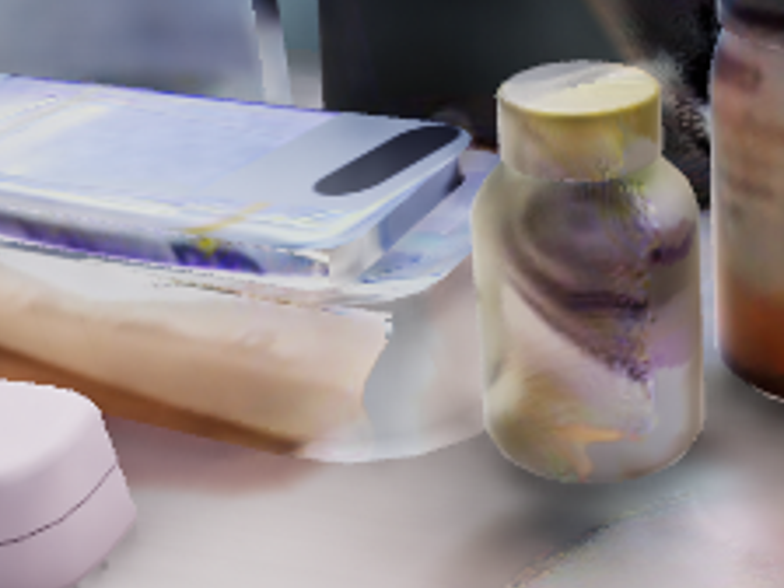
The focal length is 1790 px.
Am I right that the small cream-yellow bottle at 568,173 is wider than 1.3 in? (yes/no)
Yes.
The small cream-yellow bottle at 568,173 — how long is it? In inches, please.
3.5
What's the camera depth reading for the small cream-yellow bottle at 568,173? In inches, please.
14.2
